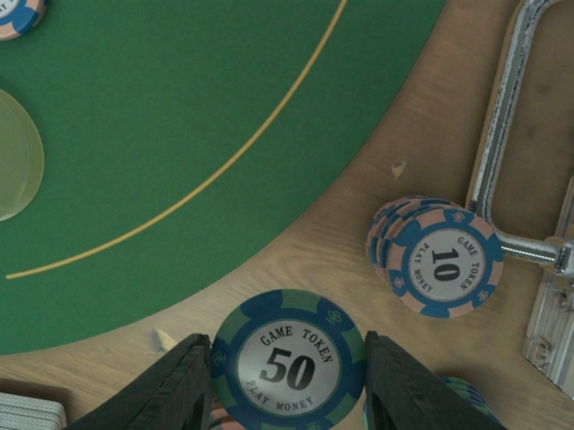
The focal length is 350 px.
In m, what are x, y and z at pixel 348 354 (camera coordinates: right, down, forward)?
(0.015, 0.034, 0.087)

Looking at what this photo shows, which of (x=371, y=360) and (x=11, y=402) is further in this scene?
(x=11, y=402)

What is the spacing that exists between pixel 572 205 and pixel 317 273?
10.9 cm

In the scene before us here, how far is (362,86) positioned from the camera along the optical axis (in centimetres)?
14.1

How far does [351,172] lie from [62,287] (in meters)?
0.138

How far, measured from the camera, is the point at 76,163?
0.488 ft

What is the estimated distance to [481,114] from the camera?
0.145 m

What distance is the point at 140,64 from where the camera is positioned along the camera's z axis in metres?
0.141

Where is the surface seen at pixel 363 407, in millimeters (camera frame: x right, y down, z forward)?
(36, 91, 166)

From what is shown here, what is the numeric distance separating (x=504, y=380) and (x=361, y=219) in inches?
4.08

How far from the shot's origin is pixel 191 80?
0.466ft

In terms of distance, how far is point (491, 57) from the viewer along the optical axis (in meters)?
0.142

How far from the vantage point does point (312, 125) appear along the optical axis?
14.4cm

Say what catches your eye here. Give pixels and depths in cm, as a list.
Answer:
- blue green poker chip (277, 337): 8.7 cm
- blue pink poker chip (461, 251): 12.2 cm

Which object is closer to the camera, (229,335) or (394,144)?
(229,335)

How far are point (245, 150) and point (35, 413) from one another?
0.506ft

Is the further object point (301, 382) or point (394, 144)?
point (394, 144)

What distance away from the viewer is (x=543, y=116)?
0.145 m
